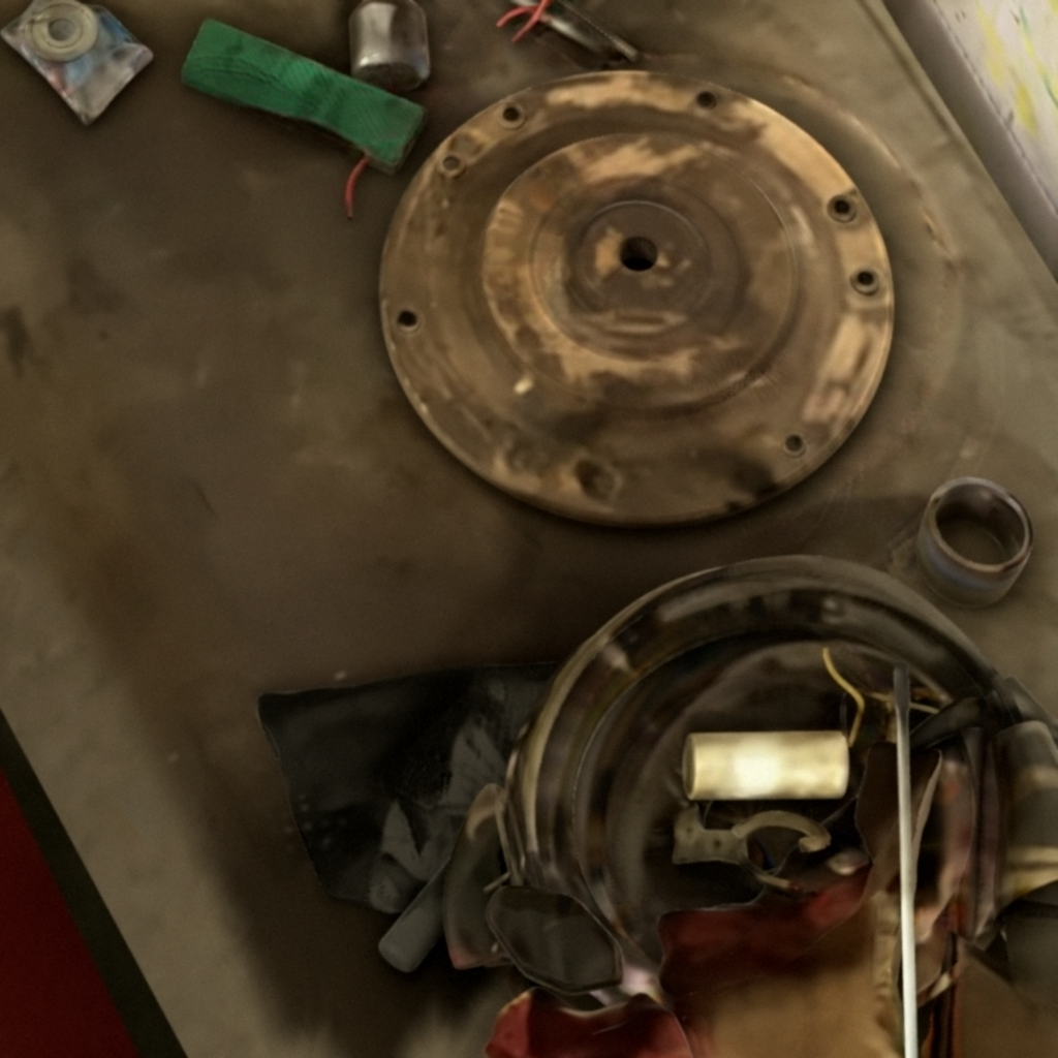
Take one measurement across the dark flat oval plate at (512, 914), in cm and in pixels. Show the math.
Real size ≈ 4.9 cm
Edge pixels: (452, 959), (547, 889)
Size in pixels = √((547 − 452)² + (959 − 889)²) = 118 px
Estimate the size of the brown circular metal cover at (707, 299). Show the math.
Real size ≈ 22.4 cm
Edge pixels: (379, 299), (893, 299)
Size in pixels = 893 − 379 = 514 px
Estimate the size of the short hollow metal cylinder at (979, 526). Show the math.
Real size ≈ 5.5 cm
Edge pixels: (944, 598), (1000, 486)
Size in pixels = √((1000 − 944)² + (598 − 486)²) = 125 px
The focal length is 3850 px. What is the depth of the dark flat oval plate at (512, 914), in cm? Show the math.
Distance from the camera = focal length × real size / size in pixels = 3850 × 4.9 / 118 = 159.9 cm
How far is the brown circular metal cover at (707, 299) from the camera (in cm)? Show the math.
Distance from the camera = focal length × real size / size in pixels = 3850 × 22.4 / 514 = 167.8 cm
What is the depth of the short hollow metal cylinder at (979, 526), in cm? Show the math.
Distance from the camera = focal length × real size / size in pixels = 3850 × 5.5 / 125 = 169.4 cm
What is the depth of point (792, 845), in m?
1.596
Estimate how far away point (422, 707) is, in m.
1.611
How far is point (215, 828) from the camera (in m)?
1.601
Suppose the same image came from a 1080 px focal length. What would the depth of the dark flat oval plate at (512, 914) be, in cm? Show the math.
Distance from the camera = focal length × real size / size in pixels = 1080 × 4.9 / 118 = 44.8 cm
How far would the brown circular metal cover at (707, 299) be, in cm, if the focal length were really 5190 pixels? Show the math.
Distance from the camera = focal length × real size / size in pixels = 5190 × 22.4 / 514 = 226.2 cm
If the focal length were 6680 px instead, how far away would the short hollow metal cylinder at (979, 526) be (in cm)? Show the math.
Distance from the camera = focal length × real size / size in pixels = 6680 × 5.5 / 125 = 293.9 cm
